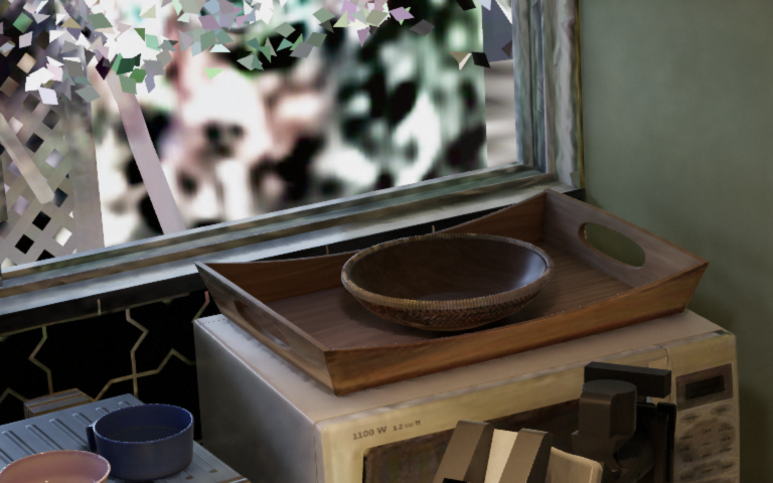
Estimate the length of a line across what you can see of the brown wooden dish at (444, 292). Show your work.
Physical span ≈ 23.8 cm
Edge pixels: (342, 282), (547, 282)
Span in pixels = 547 - 342 = 205 px
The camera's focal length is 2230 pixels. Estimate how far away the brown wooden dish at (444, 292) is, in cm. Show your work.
Distance from the camera = focal length · physical span / span in pixels = 2230 · 23.8 / 205 = 258.9 cm
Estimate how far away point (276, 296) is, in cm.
271.9
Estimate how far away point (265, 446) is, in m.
2.53
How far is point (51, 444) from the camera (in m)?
2.48
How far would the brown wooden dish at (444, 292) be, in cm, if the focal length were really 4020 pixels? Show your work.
Distance from the camera = focal length · physical span / span in pixels = 4020 · 23.8 / 205 = 466.7 cm
